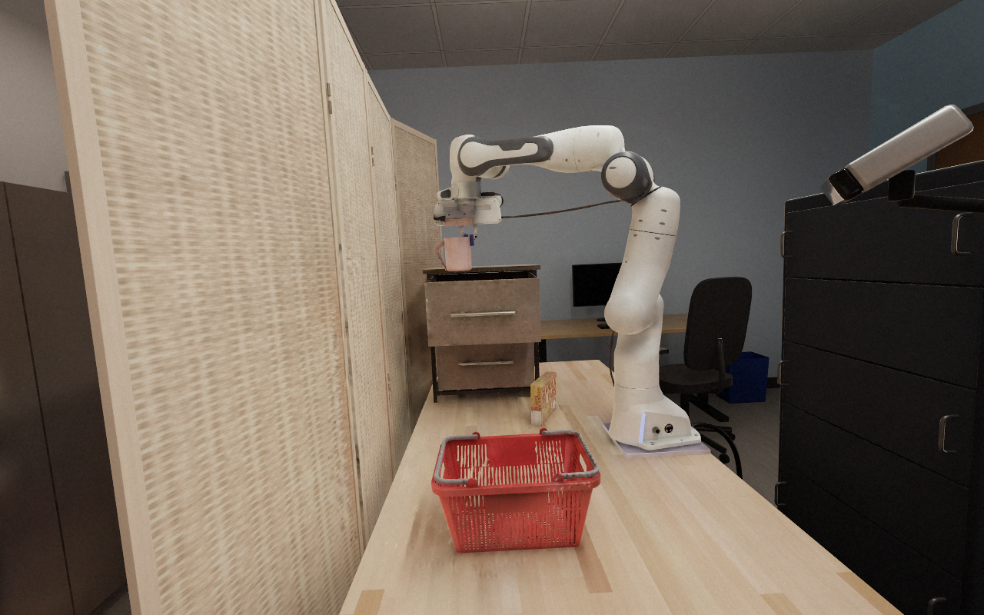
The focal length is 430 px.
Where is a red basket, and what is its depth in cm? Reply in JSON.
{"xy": [504, 454], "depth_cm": 86.6}
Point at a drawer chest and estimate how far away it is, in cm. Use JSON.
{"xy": [497, 349], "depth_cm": 151.8}
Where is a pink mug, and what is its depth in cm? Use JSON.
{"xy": [453, 250], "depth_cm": 127.3}
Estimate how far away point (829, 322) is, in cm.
93.7
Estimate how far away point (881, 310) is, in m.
0.814
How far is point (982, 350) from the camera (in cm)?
65.3
